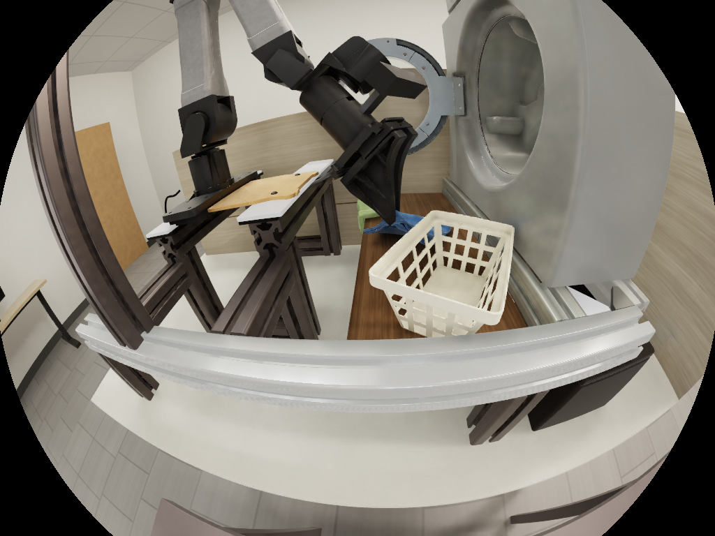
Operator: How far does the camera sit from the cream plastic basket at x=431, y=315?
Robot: 7.0in
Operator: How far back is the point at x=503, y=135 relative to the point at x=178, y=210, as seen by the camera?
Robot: 2.8in
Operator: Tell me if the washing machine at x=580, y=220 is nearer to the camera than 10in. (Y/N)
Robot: Y
